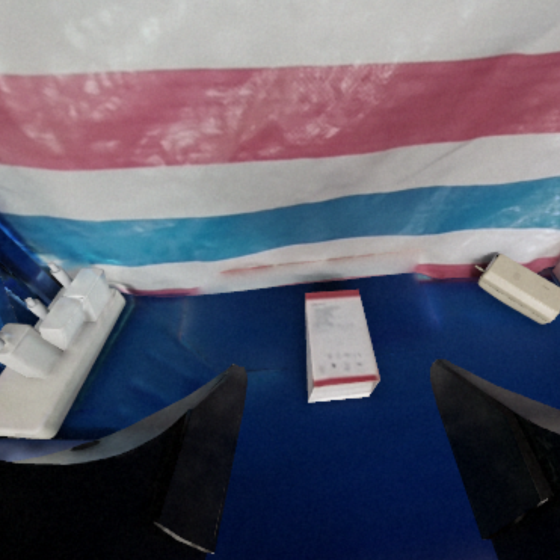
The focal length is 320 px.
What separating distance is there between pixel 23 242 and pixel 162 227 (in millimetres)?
187

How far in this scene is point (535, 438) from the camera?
0.221 feet

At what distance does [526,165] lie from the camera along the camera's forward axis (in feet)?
1.089

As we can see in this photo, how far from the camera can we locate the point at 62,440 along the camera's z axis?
1.134 ft

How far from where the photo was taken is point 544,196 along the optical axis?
366 mm

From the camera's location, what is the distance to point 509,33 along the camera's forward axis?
23.9cm

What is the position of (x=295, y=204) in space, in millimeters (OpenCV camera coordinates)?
(20, -81, 351)

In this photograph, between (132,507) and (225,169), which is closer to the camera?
(132,507)

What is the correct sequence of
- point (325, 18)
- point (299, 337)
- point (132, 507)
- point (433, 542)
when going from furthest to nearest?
point (299, 337), point (433, 542), point (325, 18), point (132, 507)

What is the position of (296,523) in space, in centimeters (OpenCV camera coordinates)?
(1.8, 22.8, 28.1)

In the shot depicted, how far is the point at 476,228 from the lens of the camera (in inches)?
15.88

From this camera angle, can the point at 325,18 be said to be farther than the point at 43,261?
No

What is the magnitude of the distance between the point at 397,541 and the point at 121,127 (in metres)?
0.439

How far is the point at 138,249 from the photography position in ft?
1.309

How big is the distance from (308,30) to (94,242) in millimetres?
319

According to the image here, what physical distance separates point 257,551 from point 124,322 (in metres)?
0.317

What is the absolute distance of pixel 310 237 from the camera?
0.397 m
